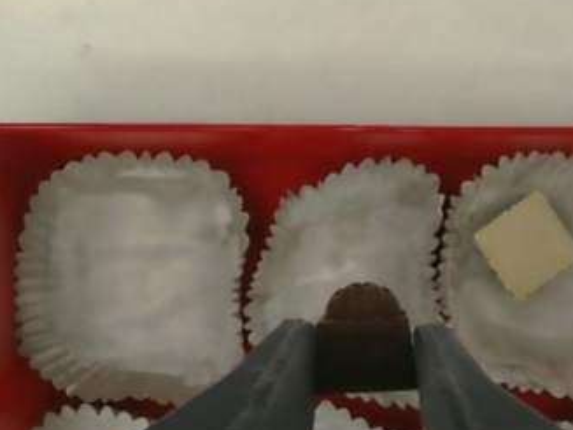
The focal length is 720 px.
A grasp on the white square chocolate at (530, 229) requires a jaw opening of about 28 millimetres.
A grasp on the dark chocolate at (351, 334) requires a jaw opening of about 19 millimetres.
